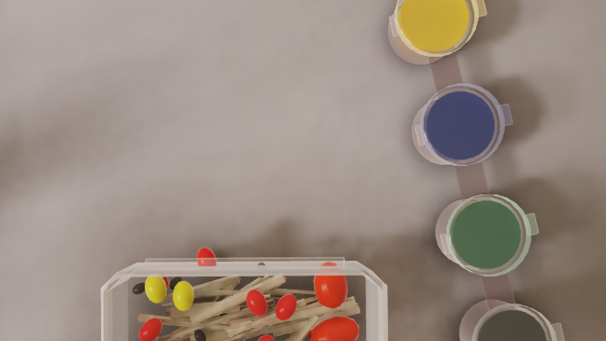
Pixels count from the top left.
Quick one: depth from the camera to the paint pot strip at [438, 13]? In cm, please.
17.6 centimeters.
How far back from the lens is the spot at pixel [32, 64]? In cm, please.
18.9 centimeters.
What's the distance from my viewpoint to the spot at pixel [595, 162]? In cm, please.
19.9 centimeters.
